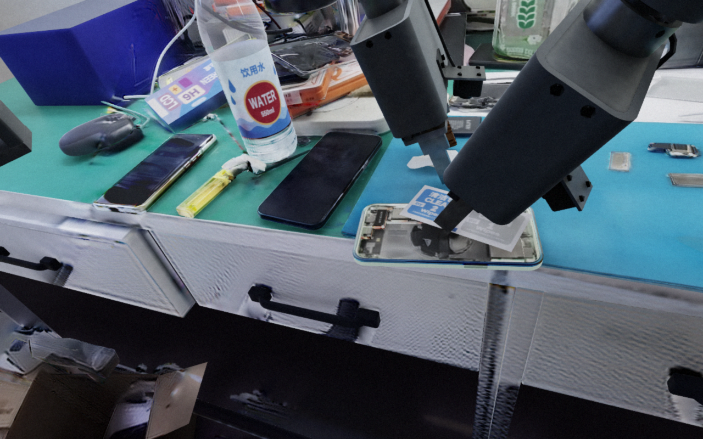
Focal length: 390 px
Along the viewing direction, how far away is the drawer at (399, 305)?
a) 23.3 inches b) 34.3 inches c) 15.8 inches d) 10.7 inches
c) 15.8 inches
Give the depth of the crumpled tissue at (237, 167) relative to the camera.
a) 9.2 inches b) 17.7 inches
b) 17.7 inches
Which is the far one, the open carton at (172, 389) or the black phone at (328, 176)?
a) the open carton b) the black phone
a) the open carton
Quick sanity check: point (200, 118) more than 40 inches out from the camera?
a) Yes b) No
b) No
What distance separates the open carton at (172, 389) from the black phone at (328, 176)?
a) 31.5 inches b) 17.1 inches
a) 31.5 inches
